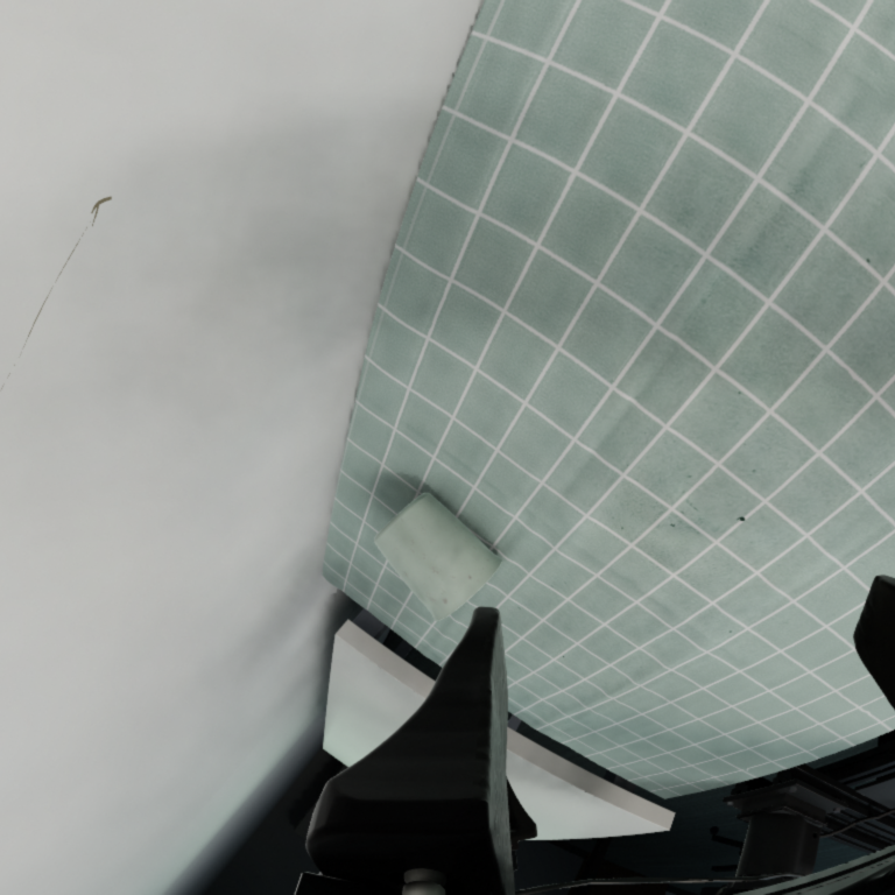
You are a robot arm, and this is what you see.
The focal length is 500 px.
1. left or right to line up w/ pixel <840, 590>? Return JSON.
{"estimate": "right"}
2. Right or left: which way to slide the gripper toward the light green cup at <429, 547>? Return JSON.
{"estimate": "left"}
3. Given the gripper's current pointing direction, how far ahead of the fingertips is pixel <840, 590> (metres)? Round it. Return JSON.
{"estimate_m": 0.15}
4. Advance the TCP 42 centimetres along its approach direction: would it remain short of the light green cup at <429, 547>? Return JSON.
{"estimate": false}
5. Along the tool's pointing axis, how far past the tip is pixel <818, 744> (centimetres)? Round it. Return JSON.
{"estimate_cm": 18}
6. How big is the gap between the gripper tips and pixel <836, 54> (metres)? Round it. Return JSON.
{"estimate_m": 0.24}
